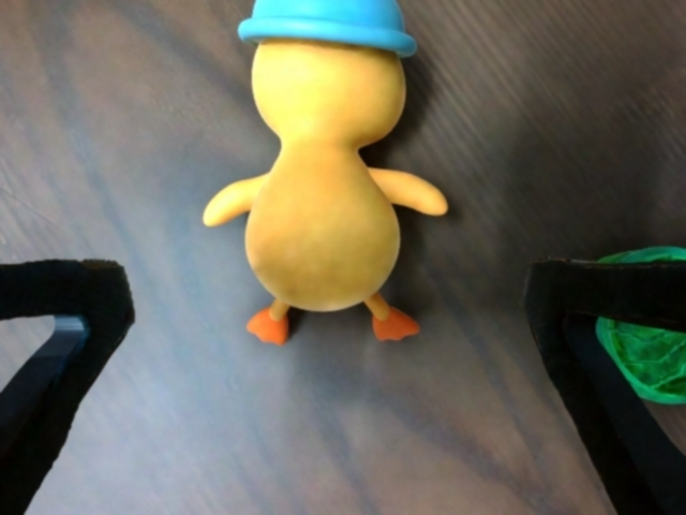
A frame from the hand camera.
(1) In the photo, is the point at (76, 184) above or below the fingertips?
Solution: The point at (76, 184) appears above the fingertips in the photo.
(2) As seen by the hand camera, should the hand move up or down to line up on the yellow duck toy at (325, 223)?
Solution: That's a move up.
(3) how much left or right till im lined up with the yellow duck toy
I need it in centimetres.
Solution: Should be 0.1cm left.
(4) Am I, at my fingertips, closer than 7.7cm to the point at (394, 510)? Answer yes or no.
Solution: no
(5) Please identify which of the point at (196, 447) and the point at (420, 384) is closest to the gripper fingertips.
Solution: closer: the point at (420, 384)
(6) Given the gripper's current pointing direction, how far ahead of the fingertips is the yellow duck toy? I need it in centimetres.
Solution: Around 1.3cm to go.
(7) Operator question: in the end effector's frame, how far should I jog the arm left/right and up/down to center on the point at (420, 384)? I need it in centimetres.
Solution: It's 3.3cm right and 5.9cm down in the gripper's frame.
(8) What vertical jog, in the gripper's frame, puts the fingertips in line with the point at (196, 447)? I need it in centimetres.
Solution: In the gripper frame, the vertical correction needed to align with the point at (196, 447) is 8.0cm down.
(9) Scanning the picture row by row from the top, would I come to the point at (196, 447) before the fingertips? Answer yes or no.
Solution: No.
